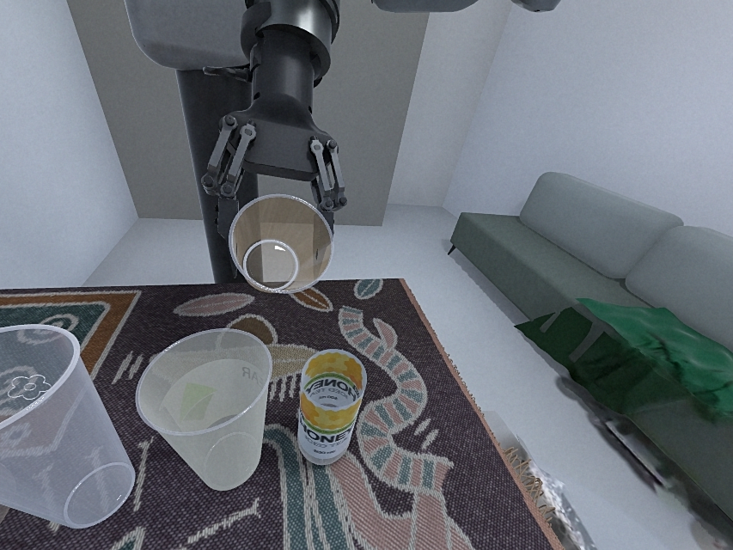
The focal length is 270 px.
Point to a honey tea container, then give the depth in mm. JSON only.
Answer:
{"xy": [329, 437], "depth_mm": 252}

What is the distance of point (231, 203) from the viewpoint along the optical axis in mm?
207

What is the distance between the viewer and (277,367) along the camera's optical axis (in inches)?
14.83

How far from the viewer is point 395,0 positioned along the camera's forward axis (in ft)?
0.918

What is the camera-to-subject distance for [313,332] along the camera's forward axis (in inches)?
17.12

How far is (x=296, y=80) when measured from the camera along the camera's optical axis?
212mm

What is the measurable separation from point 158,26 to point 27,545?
24.34 inches

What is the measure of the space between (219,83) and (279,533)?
64.0 cm

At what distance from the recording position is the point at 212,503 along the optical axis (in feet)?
0.832

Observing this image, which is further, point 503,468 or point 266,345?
point 266,345

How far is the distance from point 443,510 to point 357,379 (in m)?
0.161

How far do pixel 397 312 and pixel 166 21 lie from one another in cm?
58.2

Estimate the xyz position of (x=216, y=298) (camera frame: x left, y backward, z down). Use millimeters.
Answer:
(254, -459, 41)

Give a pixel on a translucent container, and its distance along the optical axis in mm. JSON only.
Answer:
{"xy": [189, 406], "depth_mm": 244}

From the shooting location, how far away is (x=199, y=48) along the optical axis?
436 millimetres

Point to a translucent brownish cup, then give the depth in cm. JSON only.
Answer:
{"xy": [269, 243], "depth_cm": 27.7}

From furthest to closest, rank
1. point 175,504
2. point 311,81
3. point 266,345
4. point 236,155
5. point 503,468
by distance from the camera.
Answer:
point 266,345 > point 503,468 > point 175,504 > point 311,81 > point 236,155

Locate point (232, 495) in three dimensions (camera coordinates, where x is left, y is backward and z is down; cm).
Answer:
(12.8, -26.0, 21.1)

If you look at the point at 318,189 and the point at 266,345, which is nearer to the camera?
the point at 318,189

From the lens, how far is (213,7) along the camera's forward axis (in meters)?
0.414

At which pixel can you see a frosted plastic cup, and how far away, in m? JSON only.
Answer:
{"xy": [17, 406], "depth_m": 0.192}
